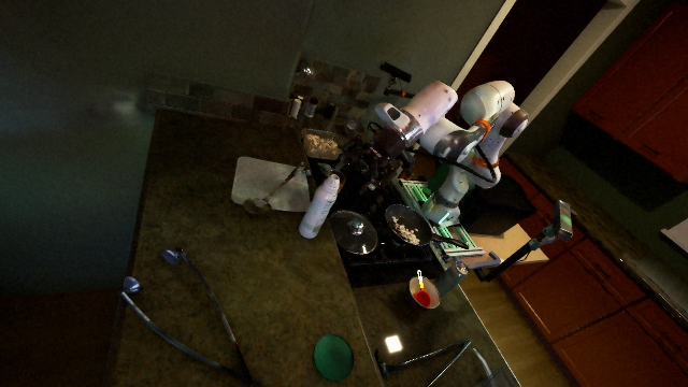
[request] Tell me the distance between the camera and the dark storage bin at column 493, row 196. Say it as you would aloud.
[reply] one thousand four hundred ninety millimetres
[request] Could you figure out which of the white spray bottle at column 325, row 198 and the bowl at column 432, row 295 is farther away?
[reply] the bowl
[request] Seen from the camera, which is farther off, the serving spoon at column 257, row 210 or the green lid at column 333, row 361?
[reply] the serving spoon
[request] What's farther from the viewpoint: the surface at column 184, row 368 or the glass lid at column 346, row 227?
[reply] the glass lid at column 346, row 227
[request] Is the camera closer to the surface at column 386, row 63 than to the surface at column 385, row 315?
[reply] no
